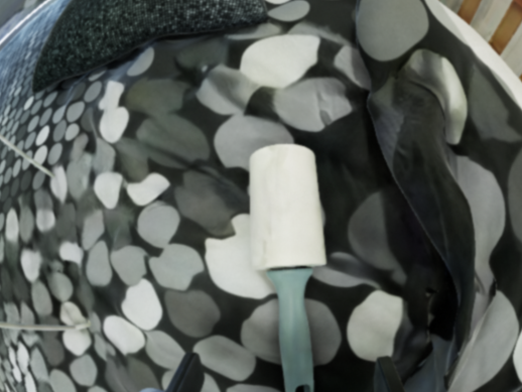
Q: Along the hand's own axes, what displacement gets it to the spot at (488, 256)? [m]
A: It's 0.158 metres right, 0.023 metres up and 0.056 metres forward.
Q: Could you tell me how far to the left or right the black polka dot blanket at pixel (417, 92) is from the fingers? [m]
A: 0.111 metres right or so.
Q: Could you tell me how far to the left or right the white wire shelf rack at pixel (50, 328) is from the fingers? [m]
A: 0.257 metres left or so.
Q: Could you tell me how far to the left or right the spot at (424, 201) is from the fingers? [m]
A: 0.098 metres right or so.
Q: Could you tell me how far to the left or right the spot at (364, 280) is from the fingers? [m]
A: 0.063 metres right or so.
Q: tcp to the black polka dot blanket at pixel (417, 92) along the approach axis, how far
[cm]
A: Something like 11.2 centimetres.
